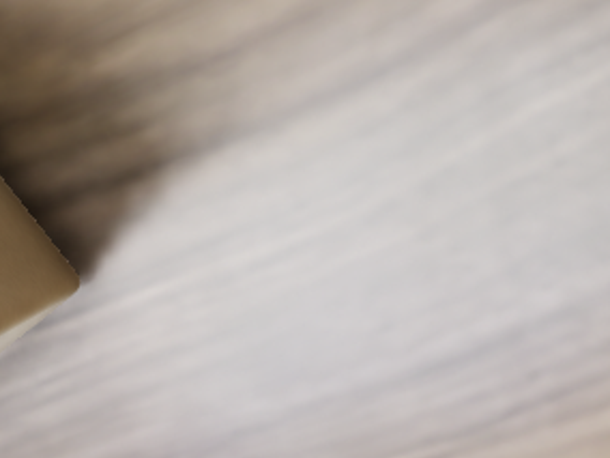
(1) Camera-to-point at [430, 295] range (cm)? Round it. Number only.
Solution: 23
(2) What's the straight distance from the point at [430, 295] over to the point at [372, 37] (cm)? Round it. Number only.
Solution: 4
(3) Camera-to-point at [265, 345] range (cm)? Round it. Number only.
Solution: 24
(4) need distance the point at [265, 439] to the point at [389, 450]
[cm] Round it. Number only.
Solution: 2
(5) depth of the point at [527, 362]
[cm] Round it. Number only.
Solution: 22
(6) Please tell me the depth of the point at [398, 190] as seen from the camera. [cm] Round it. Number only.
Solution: 22
